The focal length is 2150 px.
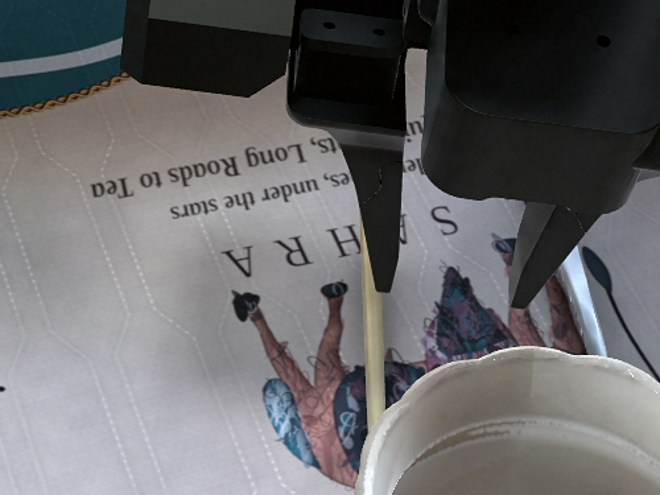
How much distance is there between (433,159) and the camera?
1.528 feet

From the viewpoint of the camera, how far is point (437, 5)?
476 mm

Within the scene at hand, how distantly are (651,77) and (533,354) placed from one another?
2.69 inches

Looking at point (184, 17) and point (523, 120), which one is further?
point (184, 17)

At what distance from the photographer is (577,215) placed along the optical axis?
549 mm

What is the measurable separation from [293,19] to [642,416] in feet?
0.423

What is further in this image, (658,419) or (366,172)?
(366,172)

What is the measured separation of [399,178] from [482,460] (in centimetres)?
7.6

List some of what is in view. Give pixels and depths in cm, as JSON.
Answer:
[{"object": "silver fork", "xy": [594, 342], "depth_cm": 63.2}]

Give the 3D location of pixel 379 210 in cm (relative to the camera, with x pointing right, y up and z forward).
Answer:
(1.3, 0.9, 55.1)

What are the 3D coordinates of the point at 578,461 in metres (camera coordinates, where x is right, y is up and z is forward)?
(0.059, -0.051, 0.512)

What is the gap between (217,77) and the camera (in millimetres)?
504

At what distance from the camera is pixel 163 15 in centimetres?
49.5

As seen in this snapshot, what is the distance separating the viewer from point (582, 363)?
18.91 inches

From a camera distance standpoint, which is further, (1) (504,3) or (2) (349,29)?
(2) (349,29)

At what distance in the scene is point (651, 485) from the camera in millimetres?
503

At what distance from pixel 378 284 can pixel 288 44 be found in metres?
0.095

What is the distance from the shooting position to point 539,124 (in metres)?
0.446
